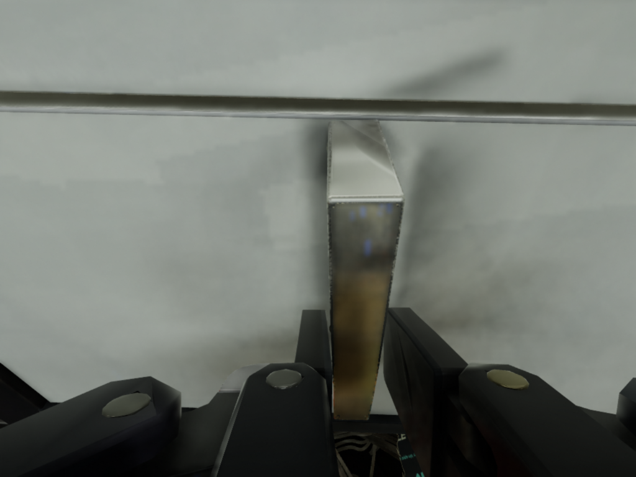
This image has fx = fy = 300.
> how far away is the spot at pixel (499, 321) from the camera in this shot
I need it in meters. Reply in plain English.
That's 0.114 metres.
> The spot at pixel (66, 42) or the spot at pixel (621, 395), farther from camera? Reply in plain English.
The spot at pixel (66, 42) is farther.
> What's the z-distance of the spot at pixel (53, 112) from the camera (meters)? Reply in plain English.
Roughly 0.070 metres.
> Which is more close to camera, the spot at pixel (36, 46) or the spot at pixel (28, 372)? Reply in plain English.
The spot at pixel (36, 46) is nearer the lens.
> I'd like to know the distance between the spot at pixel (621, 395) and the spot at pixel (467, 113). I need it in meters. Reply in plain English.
That's roughly 0.058 metres.
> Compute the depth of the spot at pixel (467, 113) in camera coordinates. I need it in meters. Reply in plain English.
Approximately 0.070 metres.
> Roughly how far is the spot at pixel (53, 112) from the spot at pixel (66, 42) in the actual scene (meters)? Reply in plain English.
I get 0.018 metres.
